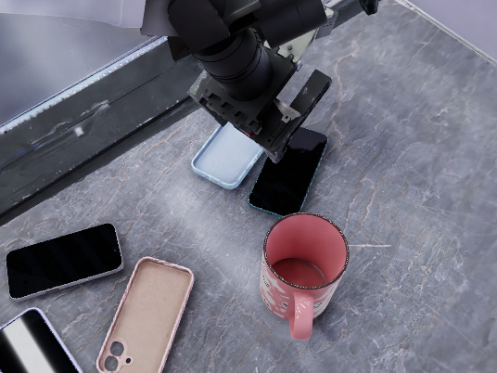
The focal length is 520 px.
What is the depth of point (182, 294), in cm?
64.0
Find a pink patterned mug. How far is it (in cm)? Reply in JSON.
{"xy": [286, 272], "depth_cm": 64.6}
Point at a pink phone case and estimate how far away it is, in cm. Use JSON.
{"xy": [147, 346], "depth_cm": 61.0}
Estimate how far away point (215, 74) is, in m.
0.494
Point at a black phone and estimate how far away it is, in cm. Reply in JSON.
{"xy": [67, 251], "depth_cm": 66.8}
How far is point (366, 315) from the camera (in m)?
0.619
